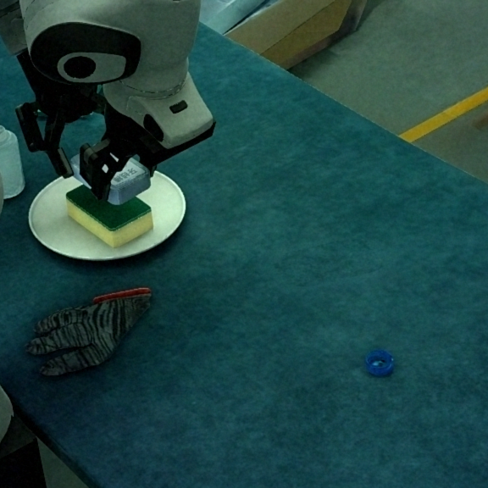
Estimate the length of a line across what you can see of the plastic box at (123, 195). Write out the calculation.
Physical span ≈ 5.7 cm
Endpoints: (109, 202), (150, 185)
Span in the image = √((150 - 109)² + (202 - 185)²) = 44 px
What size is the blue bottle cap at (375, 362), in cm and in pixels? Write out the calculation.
Physical span ≈ 3.0 cm
Endpoints: (366, 362), (393, 362)
Span in the image = 393 - 366 = 27 px
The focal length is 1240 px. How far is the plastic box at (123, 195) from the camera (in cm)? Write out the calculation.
Distance from the camera = focal length × physical span / span in the image = 1240 × 5.7 / 44 = 160.6 cm
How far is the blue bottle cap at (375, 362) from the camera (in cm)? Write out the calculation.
Distance from the camera = focal length × physical span / span in the image = 1240 × 3.0 / 27 = 137.8 cm
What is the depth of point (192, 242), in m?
1.561
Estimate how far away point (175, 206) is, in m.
1.600
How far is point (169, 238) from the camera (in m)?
1.569
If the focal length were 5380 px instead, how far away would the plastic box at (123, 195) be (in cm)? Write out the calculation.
Distance from the camera = focal length × physical span / span in the image = 5380 × 5.7 / 44 = 697.0 cm
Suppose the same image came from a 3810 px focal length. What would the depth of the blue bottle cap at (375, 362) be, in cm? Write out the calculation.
Distance from the camera = focal length × physical span / span in the image = 3810 × 3.0 / 27 = 423.3 cm
